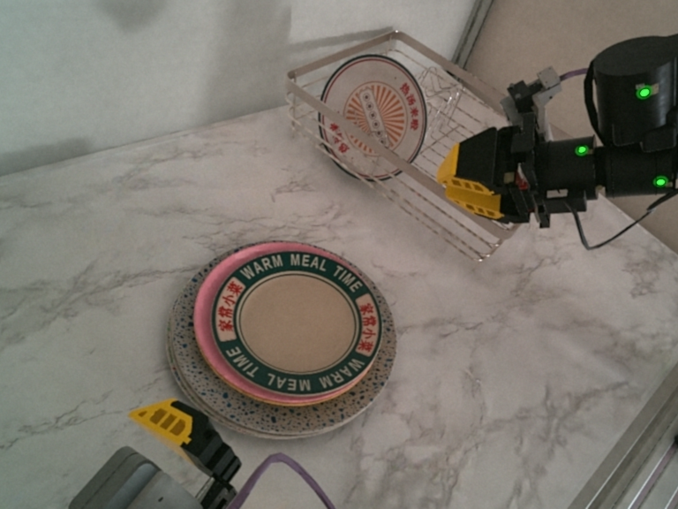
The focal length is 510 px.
Input: Tell me the distance between the camera and the metal wire dish rack near (474, 82).
Output: 0.869m
Input: Tell me the distance between the camera and the spot at pixel (403, 155).
Output: 0.732m
Input: Tell me the distance between the camera and the spot at pixel (131, 16).
Output: 0.619m
Input: Tell me the distance between the camera and the spot at pixel (669, 180).
Output: 0.397m
Input: Tell me the distance between the camera and the spot at pixel (656, 86).
Output: 0.352m
Input: Tell me the distance between the camera and the spot at pixel (12, 502).
Output: 0.438m
